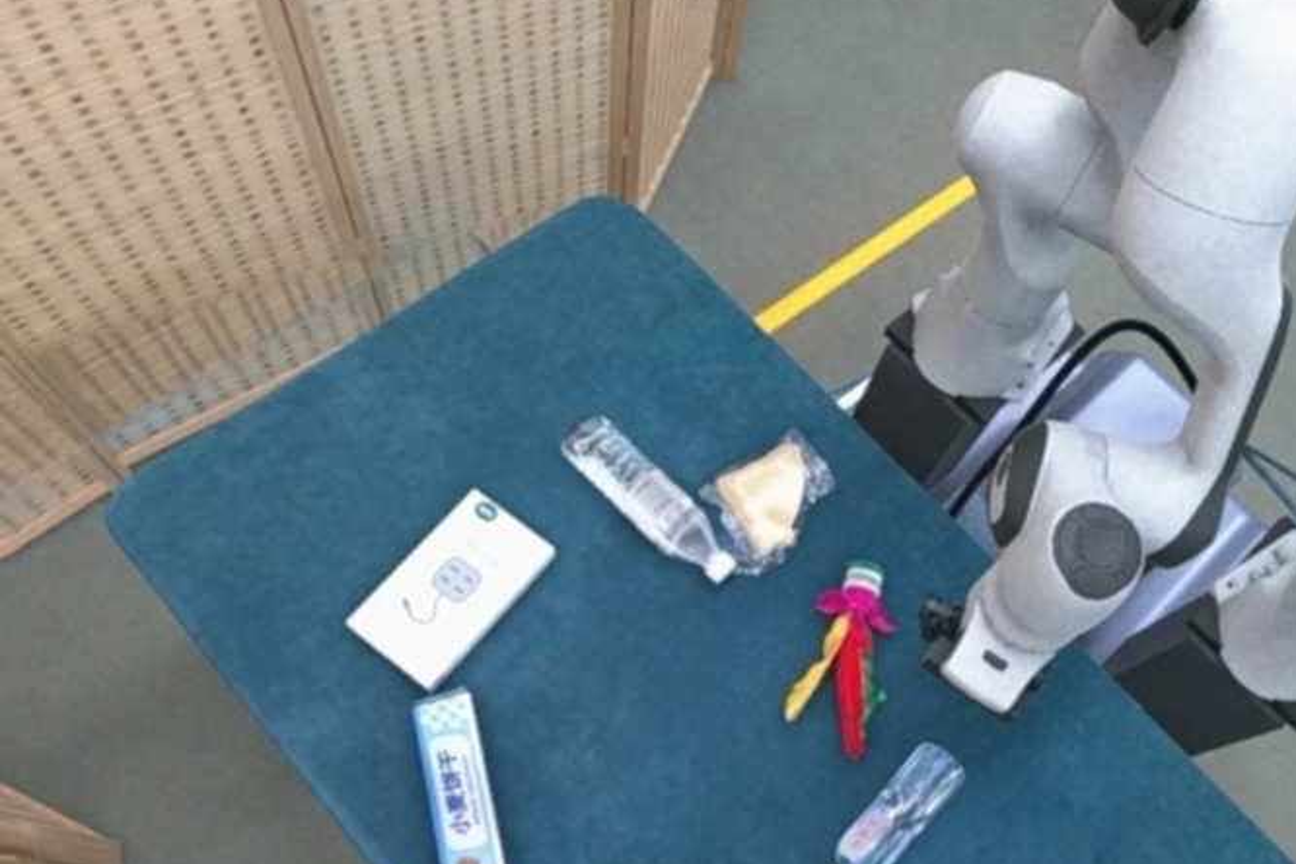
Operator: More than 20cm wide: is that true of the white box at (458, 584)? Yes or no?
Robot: no
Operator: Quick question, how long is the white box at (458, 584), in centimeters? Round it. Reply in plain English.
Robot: 19cm, roughly.
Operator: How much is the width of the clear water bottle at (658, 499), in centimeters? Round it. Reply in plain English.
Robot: That'd be about 6cm.
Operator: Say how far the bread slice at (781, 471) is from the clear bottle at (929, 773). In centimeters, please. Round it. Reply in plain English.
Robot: 37cm
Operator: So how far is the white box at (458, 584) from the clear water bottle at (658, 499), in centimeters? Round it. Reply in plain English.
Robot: About 23cm apart.
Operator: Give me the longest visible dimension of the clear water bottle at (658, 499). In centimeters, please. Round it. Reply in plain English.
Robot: Estimated 21cm.
